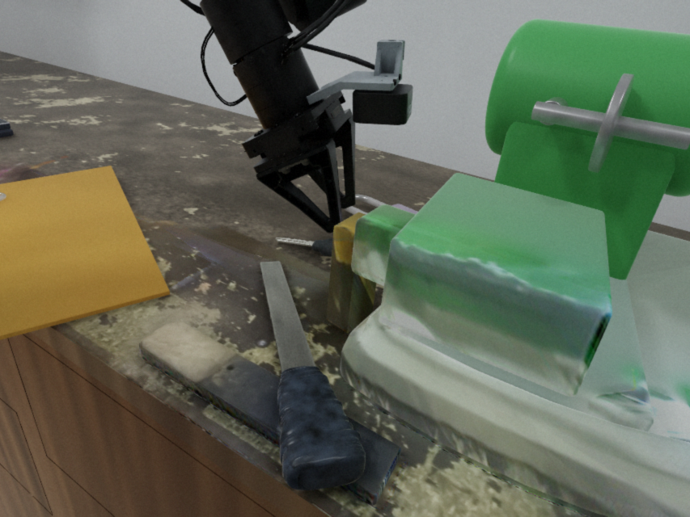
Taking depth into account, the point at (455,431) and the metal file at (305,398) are 8.3 cm apart.
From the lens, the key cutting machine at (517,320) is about 24.1 cm away.
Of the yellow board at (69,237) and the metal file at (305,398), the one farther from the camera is the yellow board.
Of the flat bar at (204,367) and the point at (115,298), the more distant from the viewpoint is the point at (115,298).
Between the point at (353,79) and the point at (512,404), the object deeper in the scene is the point at (353,79).
